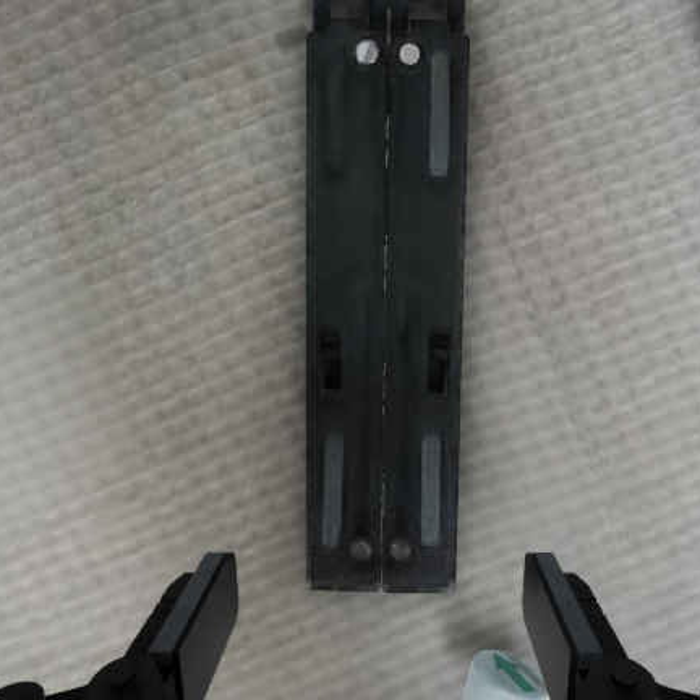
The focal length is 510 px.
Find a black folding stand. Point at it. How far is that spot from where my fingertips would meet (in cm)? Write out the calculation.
Where the fingertips would meet: pixel (380, 570), depth ≈ 14.9 cm
Black folding stand: pixel (425, 162), depth ≈ 19.3 cm
Forward = object depth - fingertip depth = 19.3 - 14.9 = 4.4 cm
Right of the fingertips ≈ 1.6 cm
Down from the fingertips ≈ -13.5 cm
Distance = sqrt(forward^2 + right^2 + down^2) = sqrt(4.4^2 + 1.6^2 + (-13.5)^2) = 14.3 cm
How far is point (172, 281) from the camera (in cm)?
21.3
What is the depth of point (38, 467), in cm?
21.9
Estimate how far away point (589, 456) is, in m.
0.220
